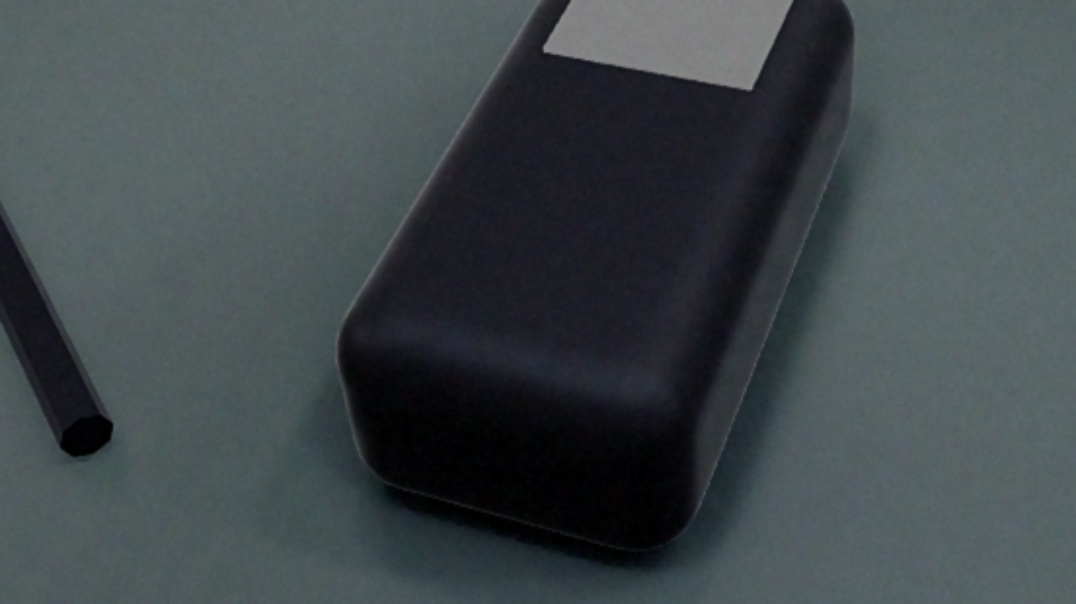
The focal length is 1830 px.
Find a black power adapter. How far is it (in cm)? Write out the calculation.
Location: (661, 277)
Edges: (437, 165), (781, 301)
Apparent size = sqrt((781 - 437)^2 + (301 - 165)^2) = 370 px
Actual size: about 4.6 cm
Distance = focal length * actual size / apparent size = 1830 * 4.6 / 370 = 22.8 cm
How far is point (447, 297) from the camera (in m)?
0.209
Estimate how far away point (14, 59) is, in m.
0.298
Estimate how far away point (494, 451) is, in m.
0.207
